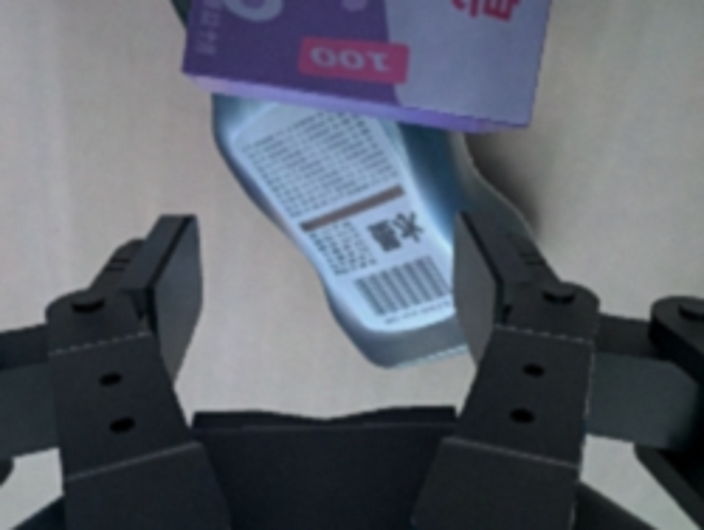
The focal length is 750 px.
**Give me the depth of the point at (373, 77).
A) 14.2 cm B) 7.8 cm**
A

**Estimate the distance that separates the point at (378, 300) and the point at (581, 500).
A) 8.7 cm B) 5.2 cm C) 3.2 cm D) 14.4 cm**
D

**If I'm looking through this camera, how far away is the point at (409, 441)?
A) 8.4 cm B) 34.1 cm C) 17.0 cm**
A

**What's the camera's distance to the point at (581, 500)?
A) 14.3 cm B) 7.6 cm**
B

